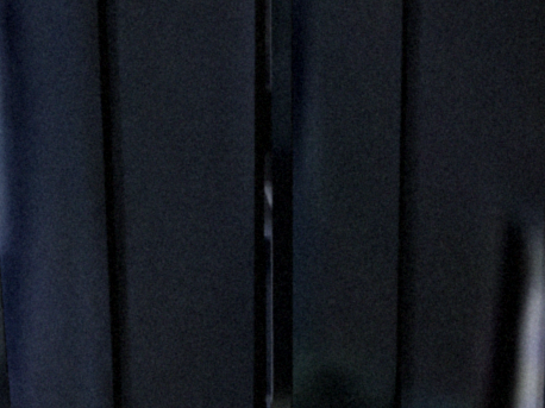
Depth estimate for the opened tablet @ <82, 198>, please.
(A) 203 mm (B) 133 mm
(B)
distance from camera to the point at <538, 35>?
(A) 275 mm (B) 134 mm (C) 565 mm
(B)
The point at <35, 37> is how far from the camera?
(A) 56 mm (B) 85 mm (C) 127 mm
(C)
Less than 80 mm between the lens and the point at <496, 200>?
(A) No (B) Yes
(A)
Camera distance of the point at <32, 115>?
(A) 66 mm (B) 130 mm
(B)
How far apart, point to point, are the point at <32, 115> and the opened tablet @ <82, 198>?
9 mm
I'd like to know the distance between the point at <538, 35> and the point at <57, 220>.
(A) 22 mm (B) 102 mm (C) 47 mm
(C)
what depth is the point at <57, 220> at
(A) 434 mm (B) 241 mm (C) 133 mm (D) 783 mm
(C)
